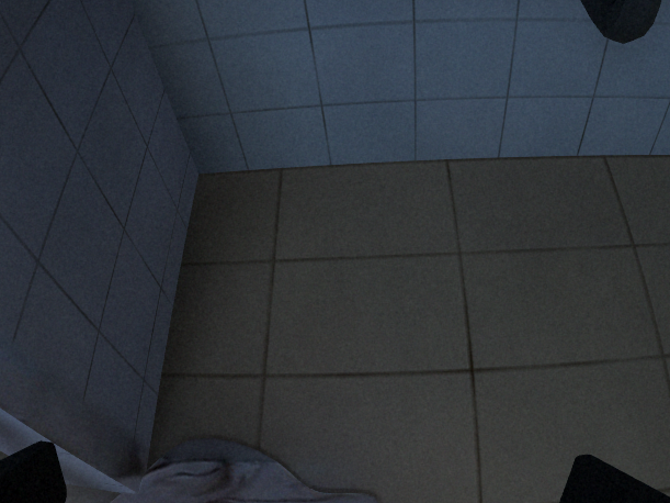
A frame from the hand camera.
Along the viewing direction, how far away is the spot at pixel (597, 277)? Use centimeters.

About 87.7 cm.

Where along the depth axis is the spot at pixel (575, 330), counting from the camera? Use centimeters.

The depth is 83.1 cm.

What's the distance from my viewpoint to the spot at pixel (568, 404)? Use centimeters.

The depth is 76.9 cm.

